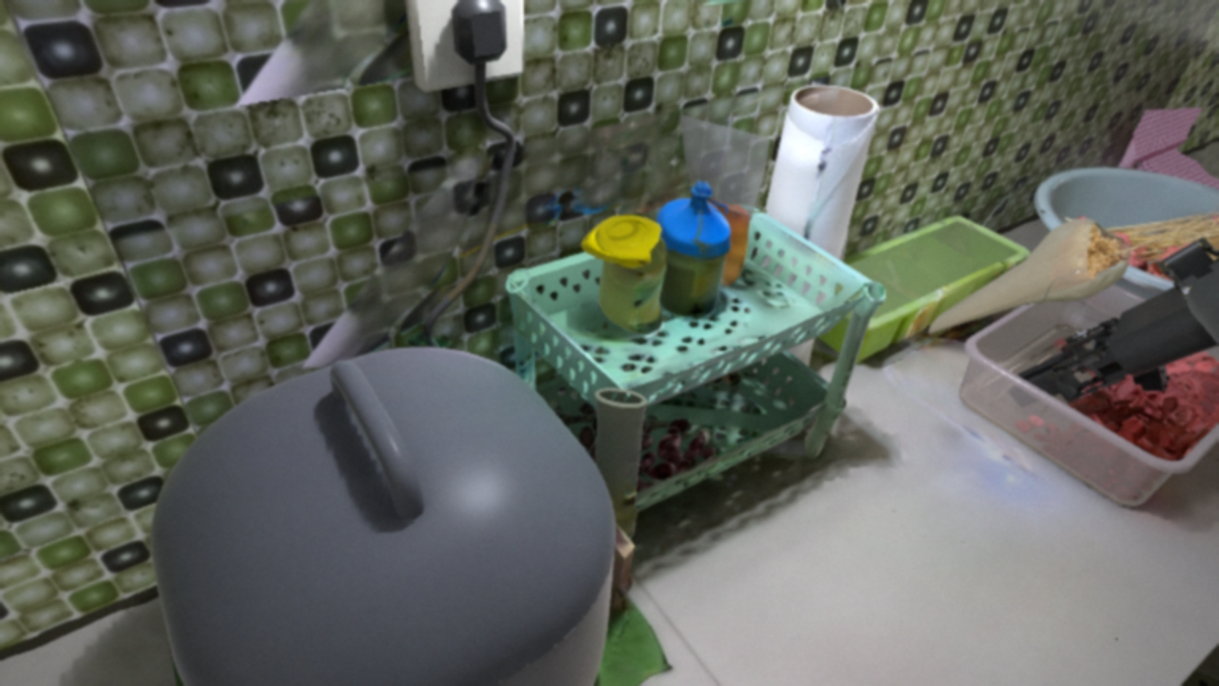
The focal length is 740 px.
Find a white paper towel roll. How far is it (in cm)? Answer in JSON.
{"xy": [821, 148], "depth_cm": 66.9}
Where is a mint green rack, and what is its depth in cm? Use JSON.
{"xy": [551, 335], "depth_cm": 58.4}
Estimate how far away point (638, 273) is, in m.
0.59
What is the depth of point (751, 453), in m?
0.70
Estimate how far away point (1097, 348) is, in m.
0.73
